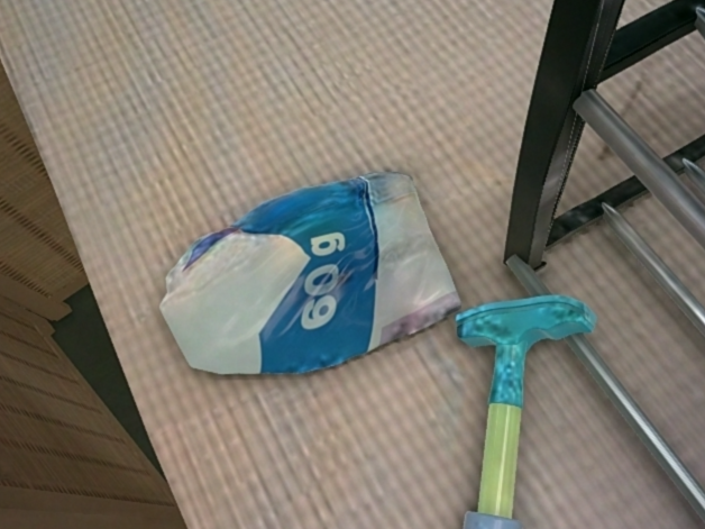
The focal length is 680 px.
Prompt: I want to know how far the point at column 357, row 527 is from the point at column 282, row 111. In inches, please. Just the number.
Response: 11.0

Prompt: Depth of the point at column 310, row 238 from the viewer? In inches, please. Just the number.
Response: 15.5

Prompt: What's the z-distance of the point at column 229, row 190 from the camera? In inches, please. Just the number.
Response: 18.1

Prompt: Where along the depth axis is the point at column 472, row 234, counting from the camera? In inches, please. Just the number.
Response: 16.9

